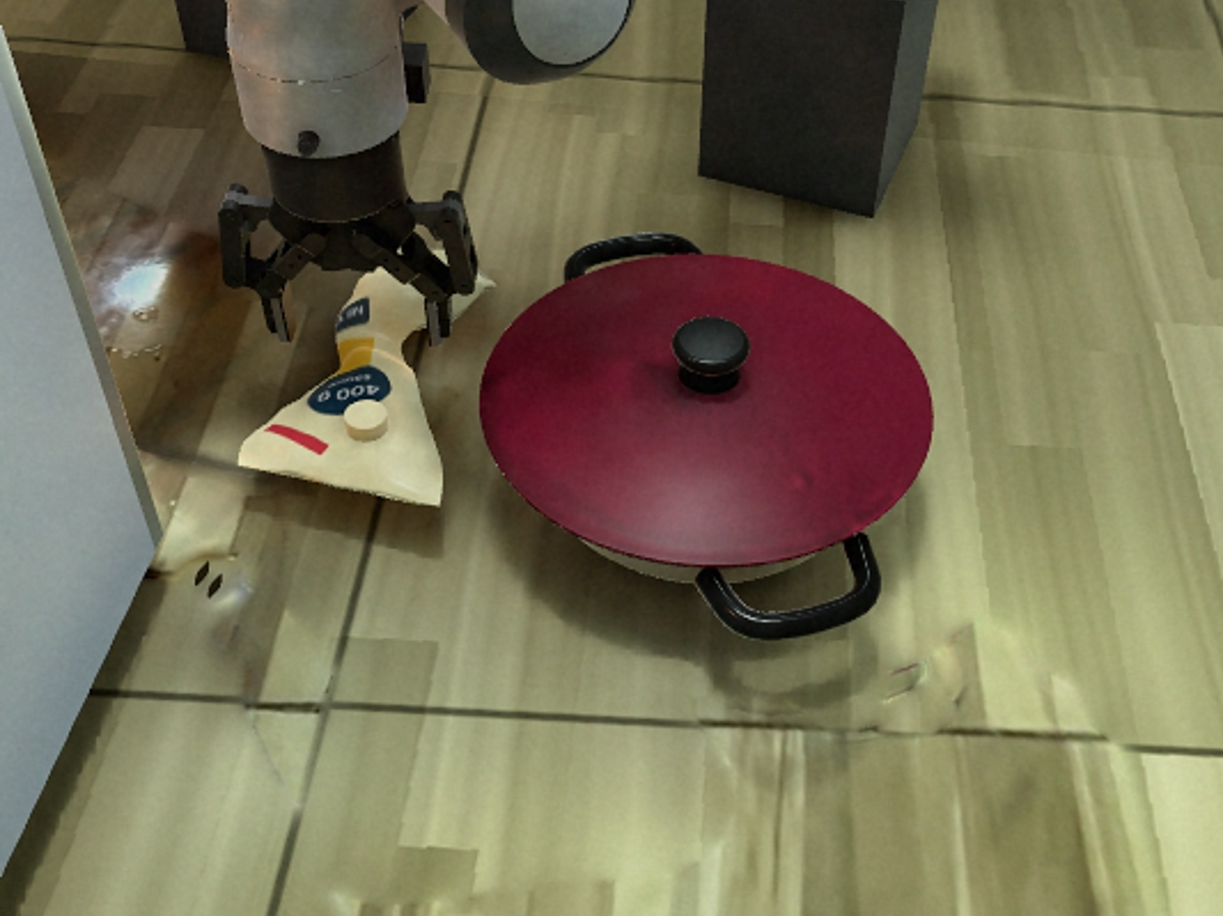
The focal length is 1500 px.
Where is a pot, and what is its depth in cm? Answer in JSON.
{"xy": [857, 556], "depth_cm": 81.4}
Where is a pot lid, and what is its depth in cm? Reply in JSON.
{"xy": [751, 370], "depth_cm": 87.8}
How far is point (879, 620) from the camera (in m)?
0.859
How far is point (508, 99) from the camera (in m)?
1.217
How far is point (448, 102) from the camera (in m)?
1.210
